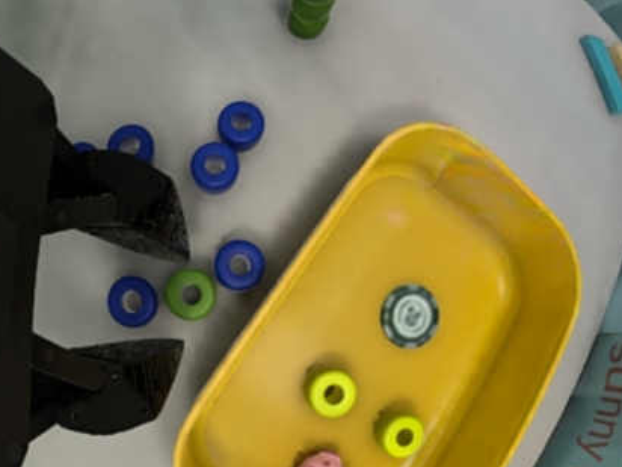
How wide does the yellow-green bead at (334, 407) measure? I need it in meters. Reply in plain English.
A gripper closing on the yellow-green bead at (334, 407) needs an opening of about 0.030 meters.
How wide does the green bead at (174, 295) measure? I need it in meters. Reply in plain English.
A gripper closing on the green bead at (174, 295) needs an opening of about 0.027 meters.
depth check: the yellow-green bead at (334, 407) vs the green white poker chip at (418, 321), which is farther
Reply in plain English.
Of the yellow-green bead at (334, 407) and the green white poker chip at (418, 321), the more remote from the camera is the green white poker chip.
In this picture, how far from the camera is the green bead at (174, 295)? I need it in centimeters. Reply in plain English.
In this image, the depth of the green bead at (174, 295) is roughly 20.4 centimeters.
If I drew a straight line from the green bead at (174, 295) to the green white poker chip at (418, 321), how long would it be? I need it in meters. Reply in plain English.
From the green bead at (174, 295) to the green white poker chip at (418, 321) it is 0.147 meters.
